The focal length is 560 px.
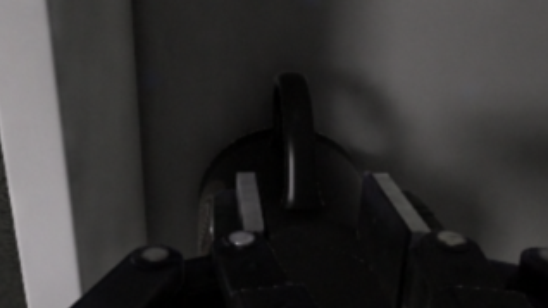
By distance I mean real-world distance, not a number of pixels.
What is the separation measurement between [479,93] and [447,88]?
0.056 ft

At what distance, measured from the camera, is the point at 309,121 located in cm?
22.9

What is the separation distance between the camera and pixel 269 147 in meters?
0.276

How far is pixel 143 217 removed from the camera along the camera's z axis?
1.007 ft

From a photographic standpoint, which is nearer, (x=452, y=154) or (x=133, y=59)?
(x=133, y=59)

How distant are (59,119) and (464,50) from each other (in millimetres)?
210

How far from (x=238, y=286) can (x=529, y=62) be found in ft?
0.786

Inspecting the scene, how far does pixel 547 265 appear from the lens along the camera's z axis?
0.121 meters

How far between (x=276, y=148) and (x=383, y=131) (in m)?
0.063

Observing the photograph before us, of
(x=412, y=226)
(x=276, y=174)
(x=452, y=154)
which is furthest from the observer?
(x=452, y=154)

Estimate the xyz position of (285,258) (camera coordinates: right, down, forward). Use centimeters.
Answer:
(0.4, 4.0, 22.4)

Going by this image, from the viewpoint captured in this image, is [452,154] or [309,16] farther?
[452,154]

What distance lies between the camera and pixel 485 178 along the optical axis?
320 millimetres

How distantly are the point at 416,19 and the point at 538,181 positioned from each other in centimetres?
11.7

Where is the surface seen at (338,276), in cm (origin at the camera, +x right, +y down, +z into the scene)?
(2.4, 4.7, 23.0)

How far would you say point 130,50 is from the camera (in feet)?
0.843

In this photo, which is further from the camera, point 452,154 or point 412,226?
point 452,154

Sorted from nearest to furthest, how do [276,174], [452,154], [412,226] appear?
1. [412,226]
2. [276,174]
3. [452,154]

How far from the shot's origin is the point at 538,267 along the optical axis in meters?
0.120

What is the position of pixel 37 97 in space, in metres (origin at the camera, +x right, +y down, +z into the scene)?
(-0.062, -0.015, 0.142)

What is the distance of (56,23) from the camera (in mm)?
138

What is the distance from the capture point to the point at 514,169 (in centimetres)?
32.0
